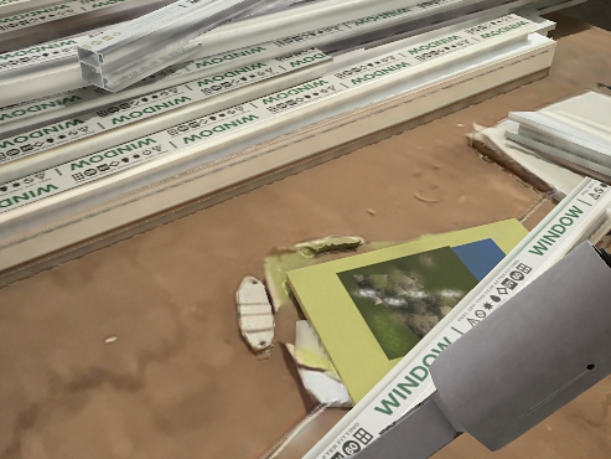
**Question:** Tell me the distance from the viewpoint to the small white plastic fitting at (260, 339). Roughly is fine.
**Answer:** 70 cm

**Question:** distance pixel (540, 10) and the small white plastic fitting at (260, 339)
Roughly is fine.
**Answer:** 97 cm

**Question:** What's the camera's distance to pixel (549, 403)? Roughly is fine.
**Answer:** 31 cm

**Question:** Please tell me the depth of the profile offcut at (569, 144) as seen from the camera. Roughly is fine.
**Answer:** 96 cm

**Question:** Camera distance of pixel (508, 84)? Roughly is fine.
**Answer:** 117 cm

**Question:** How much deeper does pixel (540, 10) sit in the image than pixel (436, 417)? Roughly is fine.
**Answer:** 101 cm

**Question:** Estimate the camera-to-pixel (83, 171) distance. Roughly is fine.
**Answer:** 81 cm

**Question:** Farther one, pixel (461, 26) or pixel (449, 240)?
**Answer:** pixel (461, 26)

